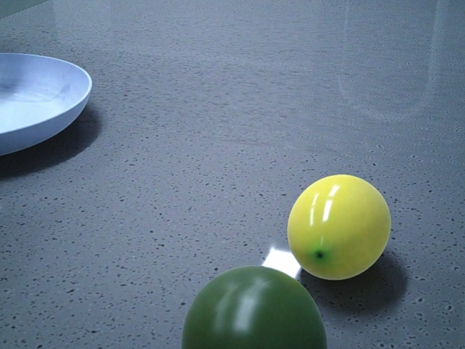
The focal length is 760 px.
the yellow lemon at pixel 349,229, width approx. 6 cm
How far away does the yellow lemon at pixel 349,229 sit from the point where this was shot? approx. 40 cm
